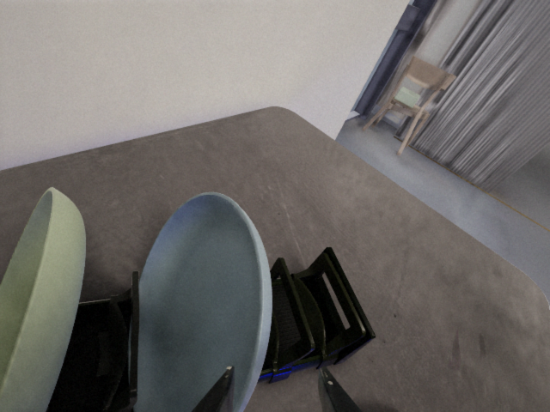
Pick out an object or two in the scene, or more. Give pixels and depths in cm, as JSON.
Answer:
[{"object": "black plate rack", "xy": [319, 331], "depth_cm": 32.7}]

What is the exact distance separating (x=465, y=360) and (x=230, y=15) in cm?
67.2

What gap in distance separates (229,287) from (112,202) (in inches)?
10.54

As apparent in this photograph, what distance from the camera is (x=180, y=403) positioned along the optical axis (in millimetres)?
225

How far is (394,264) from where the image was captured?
48.4 centimetres

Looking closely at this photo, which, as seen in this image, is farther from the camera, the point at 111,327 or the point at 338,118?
the point at 338,118

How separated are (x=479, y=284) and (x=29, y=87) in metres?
0.773

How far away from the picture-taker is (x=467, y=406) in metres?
0.346

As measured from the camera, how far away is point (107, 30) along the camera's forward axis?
0.366 meters

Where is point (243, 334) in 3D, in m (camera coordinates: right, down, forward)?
(-0.023, 0.094, 0.200)

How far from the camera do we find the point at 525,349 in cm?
44.1

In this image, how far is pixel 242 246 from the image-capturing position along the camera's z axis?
228 mm

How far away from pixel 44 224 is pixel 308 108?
871 mm

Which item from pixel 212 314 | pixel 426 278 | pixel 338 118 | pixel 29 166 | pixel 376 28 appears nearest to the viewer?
pixel 212 314

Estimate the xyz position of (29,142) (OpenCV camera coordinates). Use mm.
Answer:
(-341, -89, 381)

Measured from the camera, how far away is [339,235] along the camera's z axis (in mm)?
491

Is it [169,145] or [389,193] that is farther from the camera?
[389,193]

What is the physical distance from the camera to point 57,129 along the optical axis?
1.303 ft
